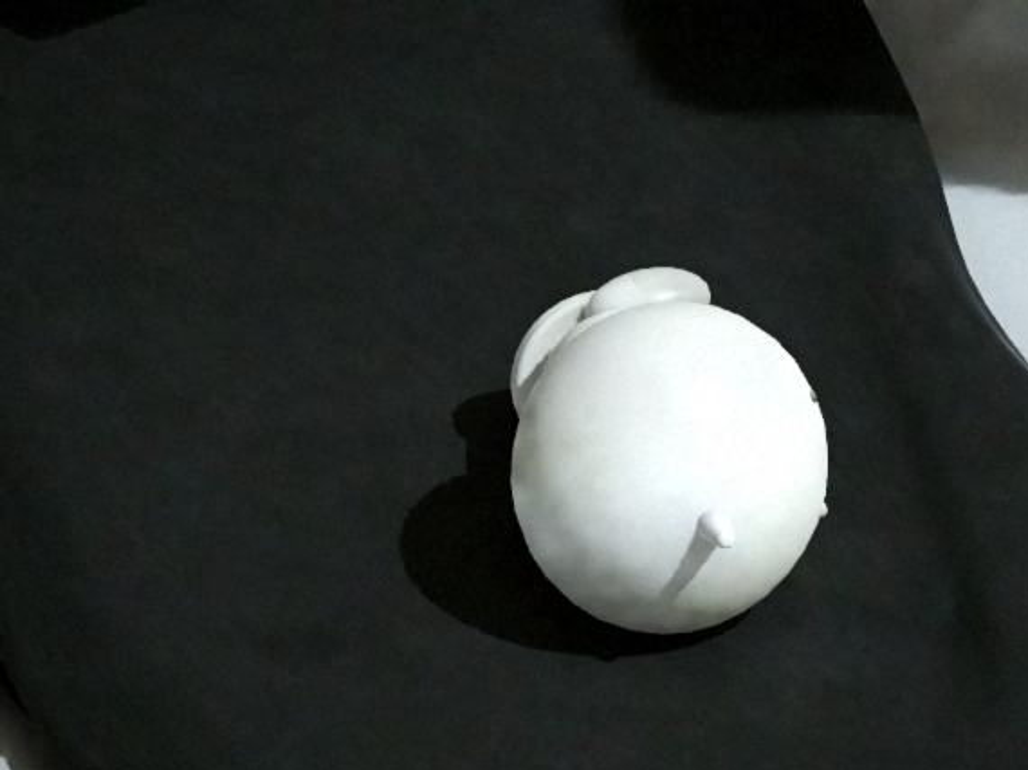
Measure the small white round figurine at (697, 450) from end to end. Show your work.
Real span ~ 4.6 cm
Edge pixels: (512, 450), (827, 450)
Span in the image = 827 - 512 = 315 px
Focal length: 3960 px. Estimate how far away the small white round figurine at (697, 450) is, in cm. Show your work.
Depth = focal length * real span / span in the image = 3960 * 4.6 / 315 = 57.8 cm
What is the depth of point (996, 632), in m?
0.591
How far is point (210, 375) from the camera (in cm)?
63.6
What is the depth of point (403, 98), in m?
0.706
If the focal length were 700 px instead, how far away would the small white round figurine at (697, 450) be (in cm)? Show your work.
Depth = focal length * real span / span in the image = 700 * 4.6 / 315 = 10.2 cm
